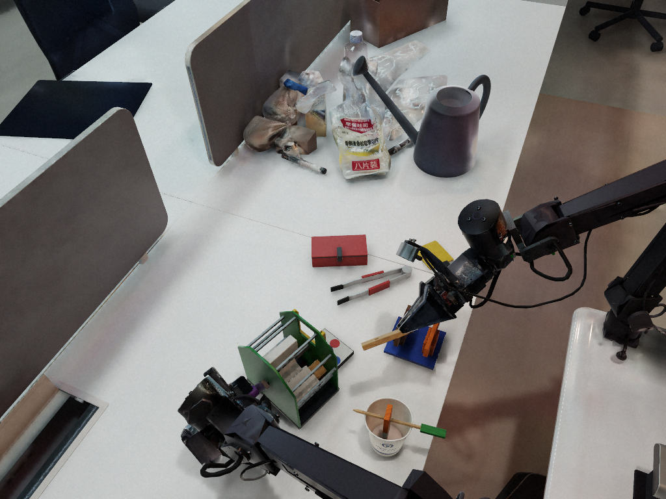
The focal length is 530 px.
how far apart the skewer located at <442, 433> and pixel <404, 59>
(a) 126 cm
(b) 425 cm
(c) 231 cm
a
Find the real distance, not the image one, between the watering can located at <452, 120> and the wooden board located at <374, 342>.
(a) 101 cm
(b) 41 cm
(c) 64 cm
c
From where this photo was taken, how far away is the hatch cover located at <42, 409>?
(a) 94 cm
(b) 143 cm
a
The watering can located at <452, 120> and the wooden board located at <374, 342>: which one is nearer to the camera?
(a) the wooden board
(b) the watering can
a
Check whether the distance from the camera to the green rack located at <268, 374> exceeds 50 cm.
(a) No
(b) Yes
b
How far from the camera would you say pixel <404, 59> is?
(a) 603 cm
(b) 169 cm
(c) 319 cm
b
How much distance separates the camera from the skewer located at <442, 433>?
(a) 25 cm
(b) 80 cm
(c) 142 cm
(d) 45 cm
b
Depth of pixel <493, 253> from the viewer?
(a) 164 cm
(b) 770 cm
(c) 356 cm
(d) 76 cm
d
